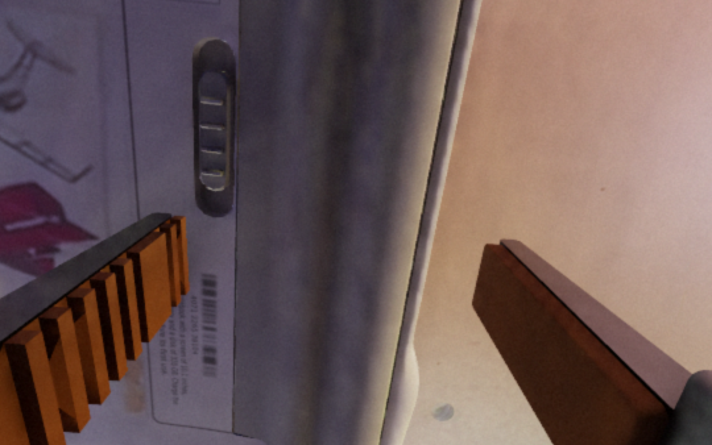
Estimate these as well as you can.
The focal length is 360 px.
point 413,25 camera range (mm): 73
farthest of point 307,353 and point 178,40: point 307,353
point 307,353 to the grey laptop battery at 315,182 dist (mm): 51
